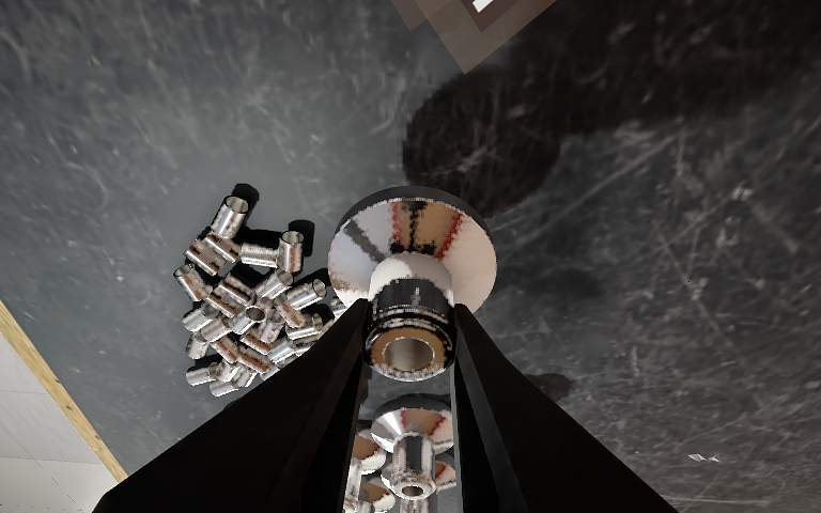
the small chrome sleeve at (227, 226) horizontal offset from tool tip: 80 mm to the left
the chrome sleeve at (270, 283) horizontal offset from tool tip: 68 mm to the left
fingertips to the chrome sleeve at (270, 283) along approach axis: 57 mm
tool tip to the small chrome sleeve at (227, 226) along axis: 56 mm
